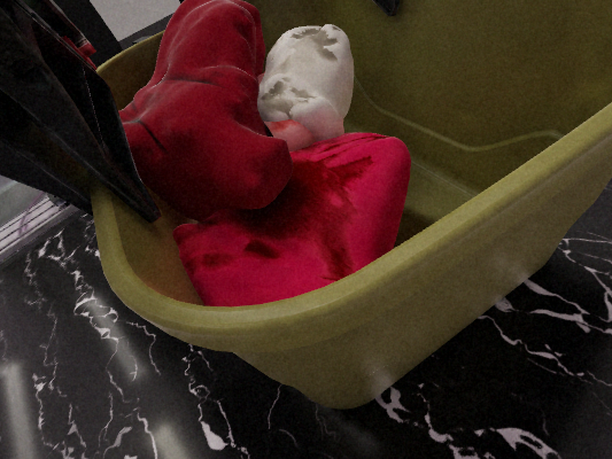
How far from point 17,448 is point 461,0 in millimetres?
491

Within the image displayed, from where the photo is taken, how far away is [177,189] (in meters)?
0.225

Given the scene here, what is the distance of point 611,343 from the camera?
0.204m

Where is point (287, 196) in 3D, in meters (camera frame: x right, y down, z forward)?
(-0.012, -0.021, 0.215)

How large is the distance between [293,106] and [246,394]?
0.725 ft

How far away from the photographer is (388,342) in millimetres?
134

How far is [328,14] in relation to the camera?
0.367 metres

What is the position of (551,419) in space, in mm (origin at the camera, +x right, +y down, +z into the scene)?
(140, 108, 188)

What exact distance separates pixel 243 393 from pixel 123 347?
0.139m

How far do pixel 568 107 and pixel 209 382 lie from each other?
1.043ft

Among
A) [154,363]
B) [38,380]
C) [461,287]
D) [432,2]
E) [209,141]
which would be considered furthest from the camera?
[38,380]

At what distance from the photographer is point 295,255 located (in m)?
0.194

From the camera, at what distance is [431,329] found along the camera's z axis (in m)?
0.158

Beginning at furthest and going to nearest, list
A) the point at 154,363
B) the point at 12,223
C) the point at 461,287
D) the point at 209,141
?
the point at 12,223 > the point at 154,363 > the point at 209,141 > the point at 461,287

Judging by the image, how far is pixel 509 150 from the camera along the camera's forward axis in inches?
10.10

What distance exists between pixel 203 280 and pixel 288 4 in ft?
1.154

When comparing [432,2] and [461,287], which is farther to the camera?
[432,2]

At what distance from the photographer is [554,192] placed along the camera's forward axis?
9.9cm

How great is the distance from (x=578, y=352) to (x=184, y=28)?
38.5 cm

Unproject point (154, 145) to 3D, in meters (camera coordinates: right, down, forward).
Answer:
(-0.098, -0.054, 0.209)

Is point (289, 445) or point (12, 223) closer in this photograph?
point (289, 445)

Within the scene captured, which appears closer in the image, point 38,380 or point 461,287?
point 461,287

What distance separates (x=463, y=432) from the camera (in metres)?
0.195
